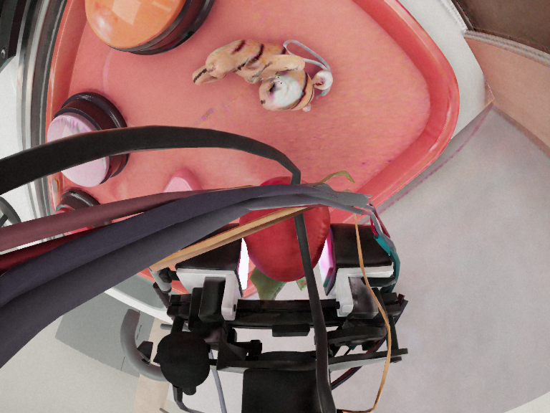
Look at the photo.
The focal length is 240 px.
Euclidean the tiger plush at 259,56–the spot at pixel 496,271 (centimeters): 18.4
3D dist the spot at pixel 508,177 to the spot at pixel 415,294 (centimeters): 10.9
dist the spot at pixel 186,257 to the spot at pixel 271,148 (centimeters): 5.1
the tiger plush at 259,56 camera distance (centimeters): 10.7
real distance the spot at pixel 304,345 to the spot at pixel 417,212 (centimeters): 15.8
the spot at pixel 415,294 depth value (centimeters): 14.0
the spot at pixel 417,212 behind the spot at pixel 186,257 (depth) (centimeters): 15.0
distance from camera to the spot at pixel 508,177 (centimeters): 10.9
